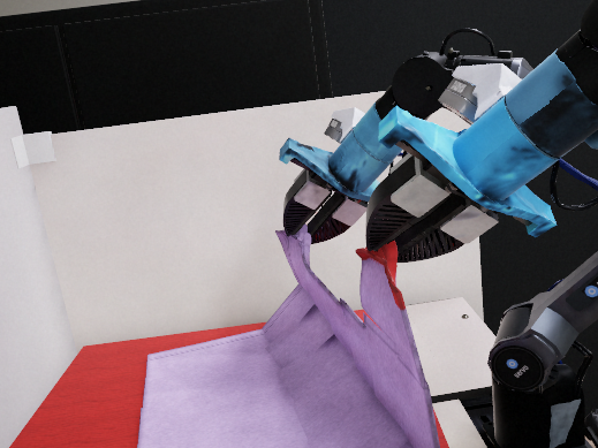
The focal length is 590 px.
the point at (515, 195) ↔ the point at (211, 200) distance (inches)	26
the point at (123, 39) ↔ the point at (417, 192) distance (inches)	39
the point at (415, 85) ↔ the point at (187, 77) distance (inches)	31
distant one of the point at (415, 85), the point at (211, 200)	point at (211, 200)
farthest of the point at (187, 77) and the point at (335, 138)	point at (187, 77)
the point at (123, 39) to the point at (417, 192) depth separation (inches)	31
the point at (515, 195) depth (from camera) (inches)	17
